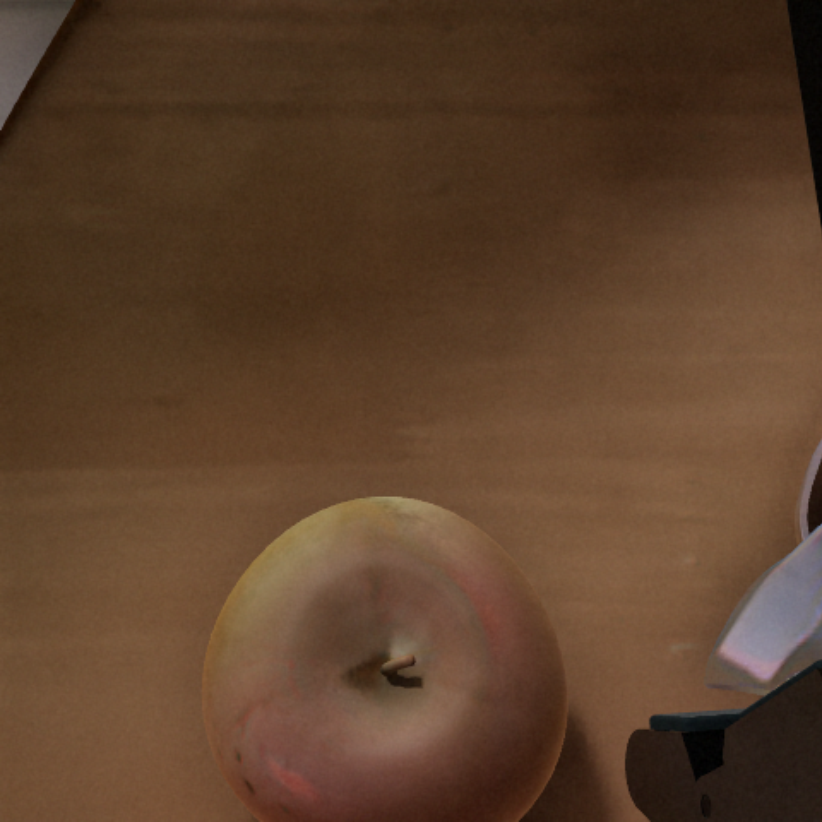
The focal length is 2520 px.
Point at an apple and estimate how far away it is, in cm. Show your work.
Pixel: (303, 687)
Edges: (205, 659), (563, 659)
Size in pixels = 563 − 205 = 358 px
True size ≈ 7.2 cm
Distance = focal length × true size ÷ size in pixels = 2520 × 7.2 ÷ 358 = 50.7 cm
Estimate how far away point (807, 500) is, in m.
0.563
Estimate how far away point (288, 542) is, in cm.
51.1
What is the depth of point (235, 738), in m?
0.498
